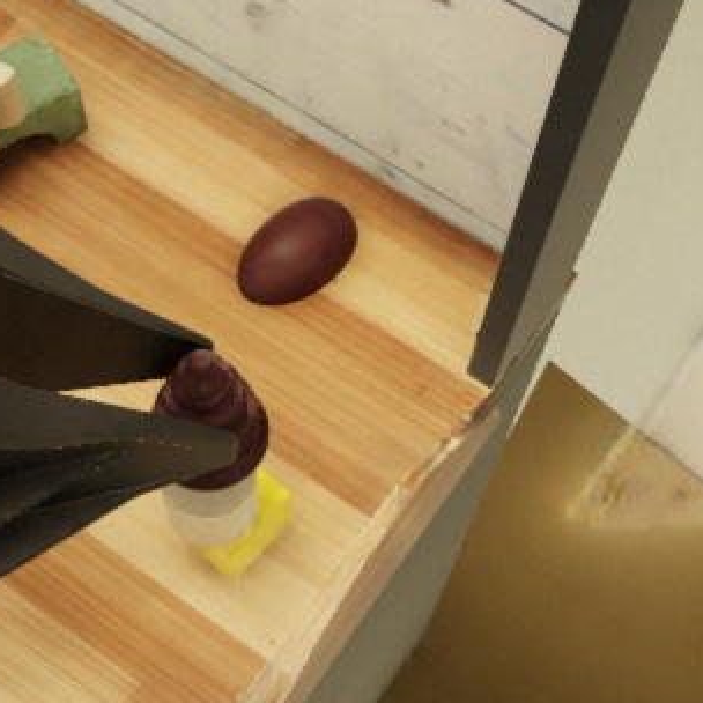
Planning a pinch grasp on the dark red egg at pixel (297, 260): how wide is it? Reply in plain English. A gripper closing on the dark red egg at pixel (297, 260) needs an opening of about 3.1 centimetres.
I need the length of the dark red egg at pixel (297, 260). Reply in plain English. Based on the photo, the length of the dark red egg at pixel (297, 260) is estimated at 4.7 centimetres.
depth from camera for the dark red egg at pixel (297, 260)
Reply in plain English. The z-distance from the camera to the dark red egg at pixel (297, 260) is 48.5 centimetres.
